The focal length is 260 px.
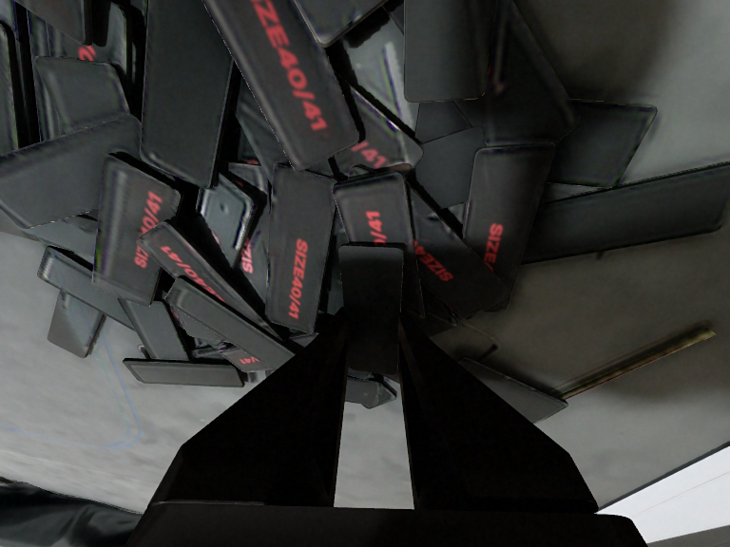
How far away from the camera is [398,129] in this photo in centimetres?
7.9

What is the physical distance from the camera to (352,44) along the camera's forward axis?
76 millimetres

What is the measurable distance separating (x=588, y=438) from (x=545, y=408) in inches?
2.05

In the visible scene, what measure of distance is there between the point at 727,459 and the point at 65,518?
24.86 inches

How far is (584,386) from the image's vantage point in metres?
0.131

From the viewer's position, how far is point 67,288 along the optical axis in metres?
0.133

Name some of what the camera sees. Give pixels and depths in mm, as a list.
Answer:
- black label (376, 320): 107 mm

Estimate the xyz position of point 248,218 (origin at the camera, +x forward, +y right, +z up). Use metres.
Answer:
(0.091, -0.041, 0.019)

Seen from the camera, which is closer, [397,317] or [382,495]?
[397,317]

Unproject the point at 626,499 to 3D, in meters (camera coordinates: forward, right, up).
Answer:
(0.182, 0.185, -0.160)

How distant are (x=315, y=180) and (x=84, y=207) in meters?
0.087

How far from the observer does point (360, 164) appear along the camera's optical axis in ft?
0.282

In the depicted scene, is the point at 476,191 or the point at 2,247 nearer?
the point at 476,191

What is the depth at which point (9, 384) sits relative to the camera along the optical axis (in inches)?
7.93

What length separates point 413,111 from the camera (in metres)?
0.083

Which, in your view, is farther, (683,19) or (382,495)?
(382,495)

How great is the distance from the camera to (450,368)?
0.065 metres

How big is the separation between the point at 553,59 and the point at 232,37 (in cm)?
8.8
